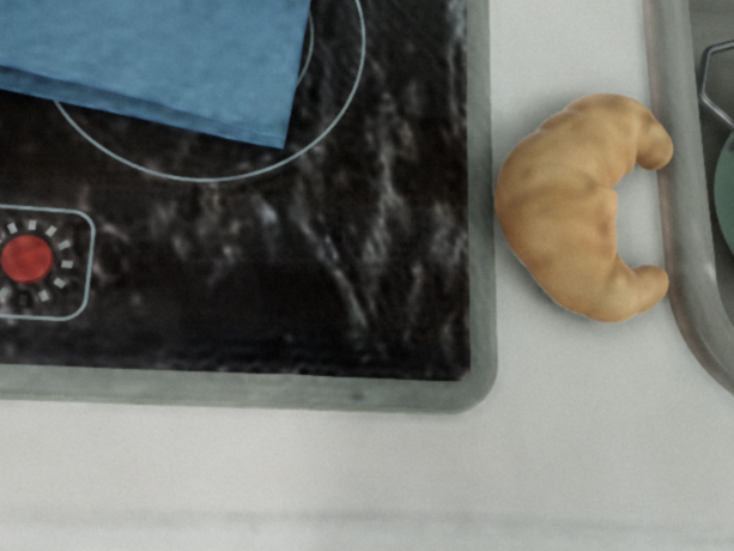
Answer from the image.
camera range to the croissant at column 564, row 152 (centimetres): 23.4
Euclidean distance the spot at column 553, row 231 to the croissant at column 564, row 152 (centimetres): 2.2
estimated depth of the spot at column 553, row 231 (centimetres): 22.7
